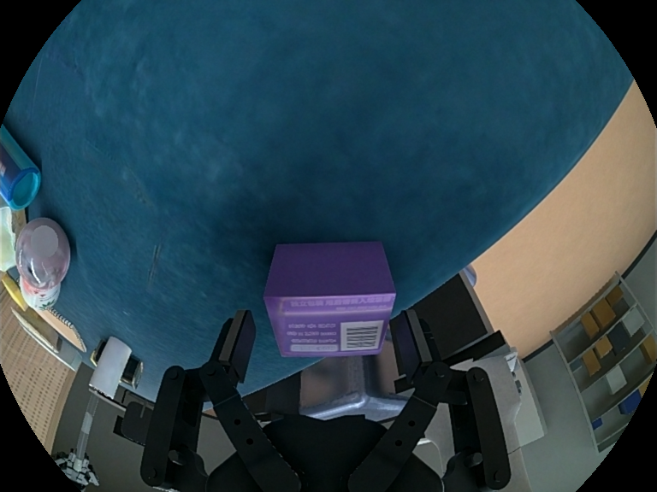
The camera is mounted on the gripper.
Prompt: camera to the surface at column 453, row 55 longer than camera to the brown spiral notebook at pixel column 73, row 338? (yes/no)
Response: no

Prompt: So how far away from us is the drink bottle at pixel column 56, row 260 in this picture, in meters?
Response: 0.116

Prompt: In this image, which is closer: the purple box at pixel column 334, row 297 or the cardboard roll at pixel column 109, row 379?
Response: purple box

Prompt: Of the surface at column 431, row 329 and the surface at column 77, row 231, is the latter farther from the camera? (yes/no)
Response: no

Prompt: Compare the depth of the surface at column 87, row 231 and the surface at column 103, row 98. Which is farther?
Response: surface at column 87, row 231

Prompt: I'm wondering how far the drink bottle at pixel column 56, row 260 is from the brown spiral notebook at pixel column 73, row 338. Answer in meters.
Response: 0.421

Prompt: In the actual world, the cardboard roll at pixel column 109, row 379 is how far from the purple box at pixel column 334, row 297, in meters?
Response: 0.397

